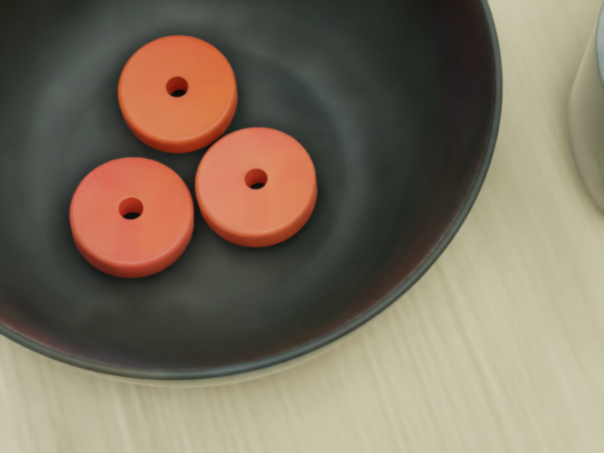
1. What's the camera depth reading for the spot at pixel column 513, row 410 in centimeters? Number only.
40.5
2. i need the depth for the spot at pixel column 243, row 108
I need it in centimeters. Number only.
44.0
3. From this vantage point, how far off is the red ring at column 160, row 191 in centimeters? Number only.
41.7
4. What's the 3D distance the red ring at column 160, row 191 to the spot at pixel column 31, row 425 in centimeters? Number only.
7.8
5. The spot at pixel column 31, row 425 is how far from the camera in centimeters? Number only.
40.5
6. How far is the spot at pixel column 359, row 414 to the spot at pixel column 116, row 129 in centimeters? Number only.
11.8
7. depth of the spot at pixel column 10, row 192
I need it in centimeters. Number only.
42.3
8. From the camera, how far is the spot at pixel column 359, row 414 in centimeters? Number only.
40.5
